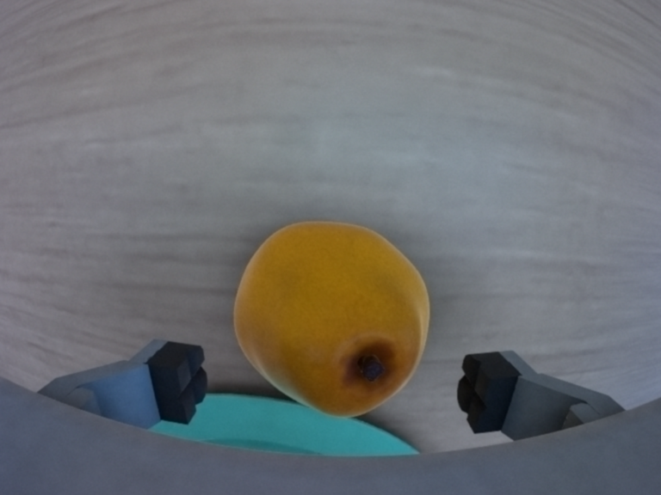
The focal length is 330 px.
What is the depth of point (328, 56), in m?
0.136
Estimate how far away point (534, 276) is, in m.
0.152
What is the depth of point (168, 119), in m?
0.140
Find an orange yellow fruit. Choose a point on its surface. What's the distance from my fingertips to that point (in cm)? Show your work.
Where the fingertips would meet: pixel (333, 374), depth ≈ 8.9 cm
Orange yellow fruit: pixel (338, 308), depth ≈ 7.7 cm
Forward = object depth - fingertip depth = 7.7 - 8.9 = -1.2 cm
Right of the fingertips ≈ 0.1 cm
Down from the fingertips ≈ -2.2 cm
Distance = √(forward² + right² + down²) = √((-1.2)² + 0.1² + (-2.2)²) = 2.5 cm
